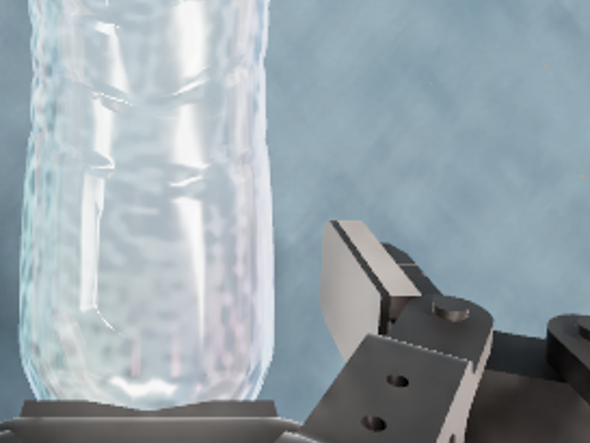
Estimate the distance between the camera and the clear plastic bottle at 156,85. 12.4 cm
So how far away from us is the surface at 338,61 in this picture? 18.1 cm
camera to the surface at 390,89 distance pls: 18.4 cm
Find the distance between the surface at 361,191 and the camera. 18.6 cm
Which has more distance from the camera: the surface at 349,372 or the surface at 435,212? The surface at 435,212
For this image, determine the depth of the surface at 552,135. 19.4 cm
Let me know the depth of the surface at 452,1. 18.5 cm
